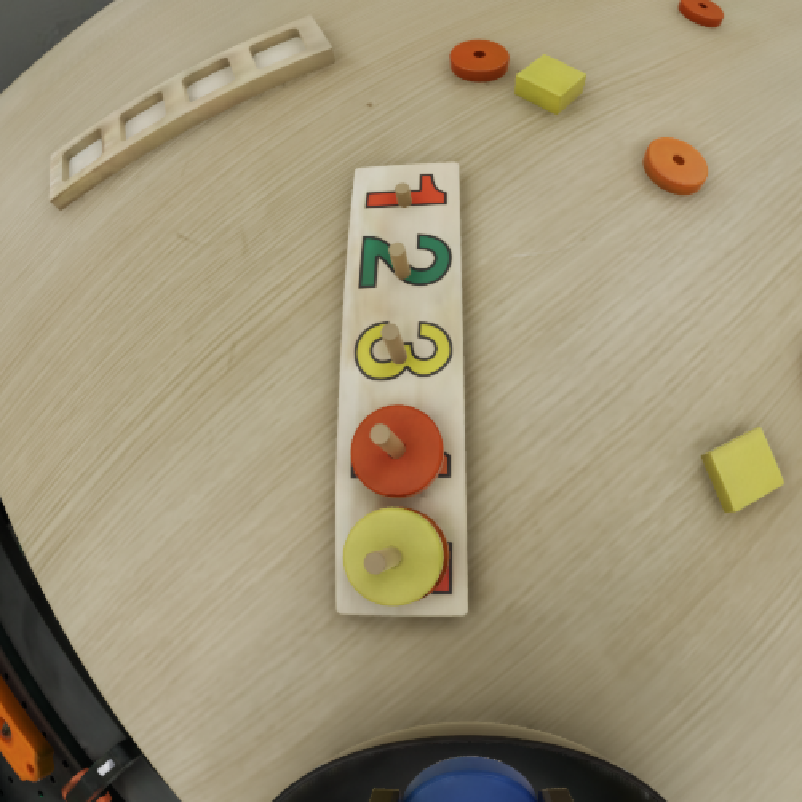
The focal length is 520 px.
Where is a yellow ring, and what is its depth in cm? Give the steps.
Pixel: (420, 569)
Opposite edges: (343, 557), (444, 557)
Size in pixels = 444 - 343 = 101 px
True size ≈ 3.7 cm
Depth = focal length · true size / size in pixels = 520 · 3.7 / 101 = 19.0 cm
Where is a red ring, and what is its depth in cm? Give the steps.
Pixel: (420, 451)
Opposite edges: (364, 418), (431, 485)
Size in pixels = √((431 - 364)² + (485 - 418)²) = 95 px
True size ≈ 3.7 cm
Depth = focal length · true size / size in pixels = 520 · 3.7 / 95 = 20.3 cm
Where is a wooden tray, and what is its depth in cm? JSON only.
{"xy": [179, 107], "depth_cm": 24.9}
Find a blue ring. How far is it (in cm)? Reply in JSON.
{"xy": [510, 798], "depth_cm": 10.9}
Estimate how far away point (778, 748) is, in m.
0.195
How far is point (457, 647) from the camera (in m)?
0.209
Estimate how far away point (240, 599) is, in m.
0.214
